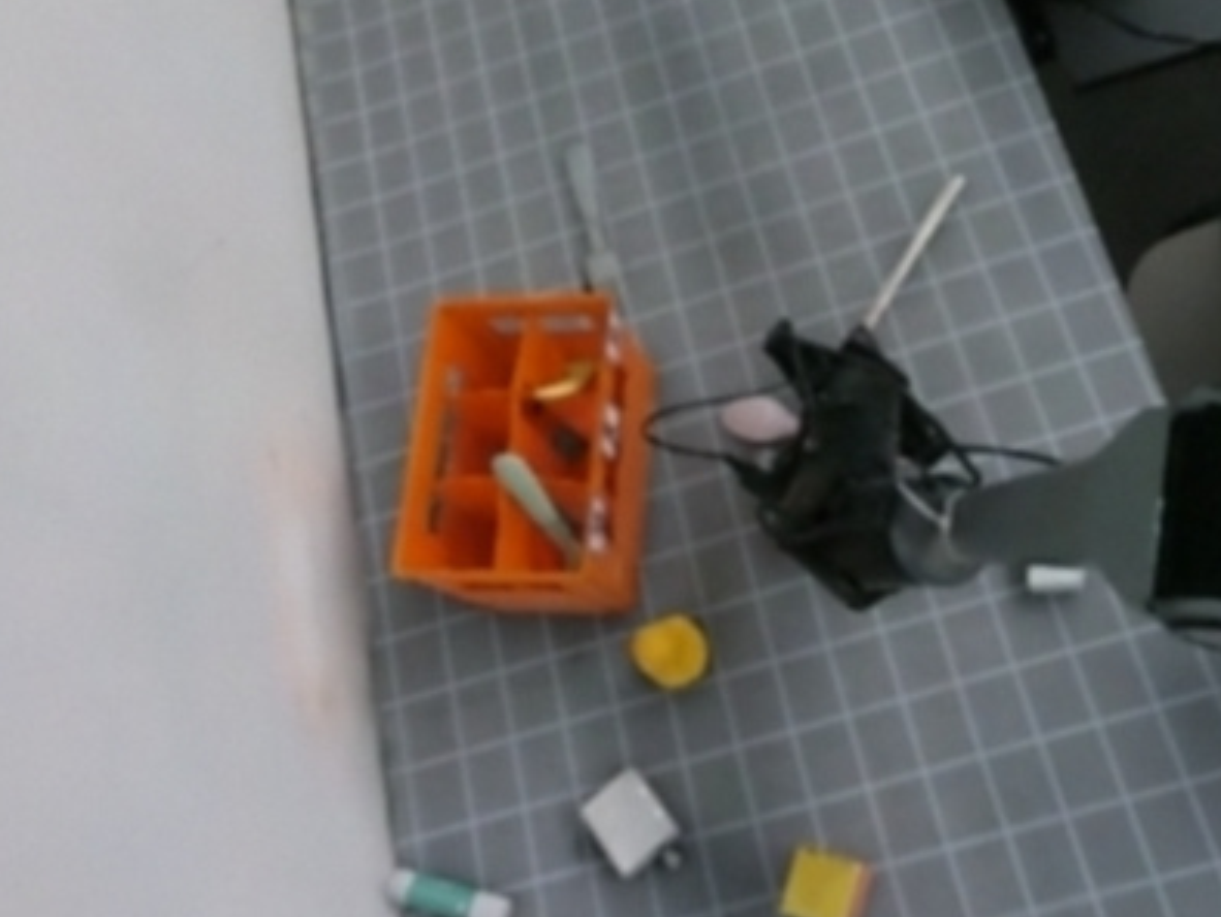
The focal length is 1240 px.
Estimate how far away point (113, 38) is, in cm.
86.0
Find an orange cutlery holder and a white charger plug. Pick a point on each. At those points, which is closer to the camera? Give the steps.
Orange cutlery holder: pixel (478, 522), depth ≈ 93.6 cm
White charger plug: pixel (636, 816), depth ≈ 81.2 cm
Comparison: 81.2 < 93.6
Answer: white charger plug
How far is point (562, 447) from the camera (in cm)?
95.7
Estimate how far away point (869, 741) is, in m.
0.825
